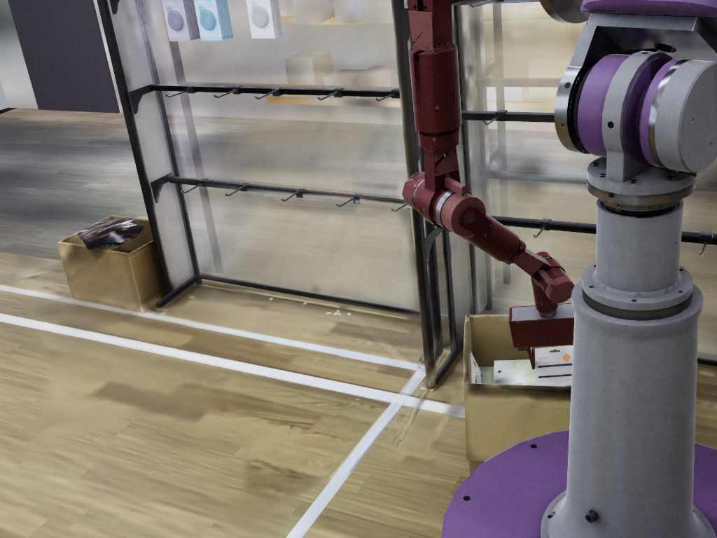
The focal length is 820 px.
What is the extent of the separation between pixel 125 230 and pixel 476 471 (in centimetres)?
176.0

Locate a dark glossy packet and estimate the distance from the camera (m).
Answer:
(103,232), 2.779 m

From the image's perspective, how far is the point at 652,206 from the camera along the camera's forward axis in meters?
0.96

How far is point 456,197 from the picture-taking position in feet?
4.21

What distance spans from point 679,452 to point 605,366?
165 millimetres

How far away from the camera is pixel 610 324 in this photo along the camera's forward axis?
1.01m

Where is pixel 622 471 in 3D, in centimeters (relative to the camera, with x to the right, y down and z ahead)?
(34.9, 26.8, 108.8)

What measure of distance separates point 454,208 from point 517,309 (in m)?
0.54

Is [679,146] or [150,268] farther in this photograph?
[150,268]

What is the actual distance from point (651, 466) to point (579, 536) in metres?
0.18

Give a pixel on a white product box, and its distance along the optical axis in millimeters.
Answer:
(260, 21), 2215 millimeters

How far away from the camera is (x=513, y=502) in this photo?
1.33m

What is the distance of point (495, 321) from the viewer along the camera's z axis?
6.319 feet

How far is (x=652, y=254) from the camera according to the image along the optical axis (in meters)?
0.98

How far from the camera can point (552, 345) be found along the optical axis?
1.76 meters

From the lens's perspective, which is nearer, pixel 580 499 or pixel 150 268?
pixel 580 499

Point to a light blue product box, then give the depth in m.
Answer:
(205, 19), 2.301 m

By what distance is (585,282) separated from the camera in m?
1.06

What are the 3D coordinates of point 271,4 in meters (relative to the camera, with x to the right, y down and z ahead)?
(-0.233, -0.707, 2.196)

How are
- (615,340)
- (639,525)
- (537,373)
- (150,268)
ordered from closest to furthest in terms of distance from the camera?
(615,340), (639,525), (537,373), (150,268)
